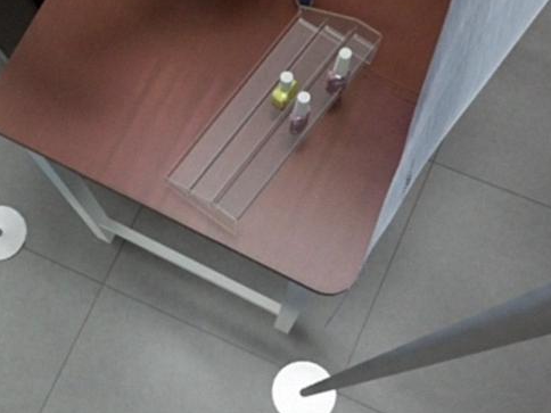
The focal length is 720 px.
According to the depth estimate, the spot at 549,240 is 1.79 m from the camera.
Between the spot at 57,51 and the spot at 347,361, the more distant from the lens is the spot at 347,361.
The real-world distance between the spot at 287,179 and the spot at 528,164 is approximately 1.00 m.
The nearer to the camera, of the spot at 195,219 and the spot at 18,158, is the spot at 195,219.
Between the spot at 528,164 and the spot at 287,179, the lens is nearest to the spot at 287,179.
